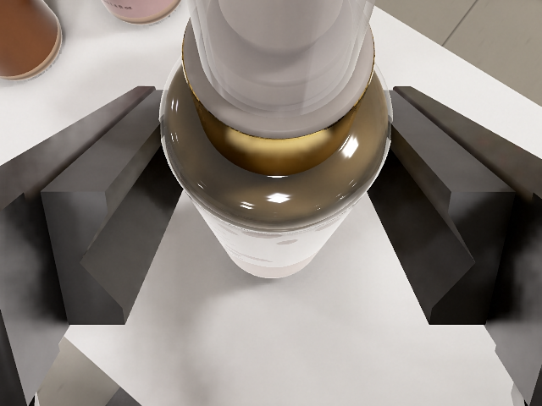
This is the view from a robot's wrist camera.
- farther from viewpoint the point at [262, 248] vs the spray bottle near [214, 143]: the point at [262, 248]
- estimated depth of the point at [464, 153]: 69 millimetres
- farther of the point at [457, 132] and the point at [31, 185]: the point at [457, 132]
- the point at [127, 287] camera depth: 66 millimetres
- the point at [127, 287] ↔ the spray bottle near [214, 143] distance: 26 millimetres
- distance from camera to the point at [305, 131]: 62 millimetres
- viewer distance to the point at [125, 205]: 78 millimetres
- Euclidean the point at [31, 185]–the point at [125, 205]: 23 millimetres
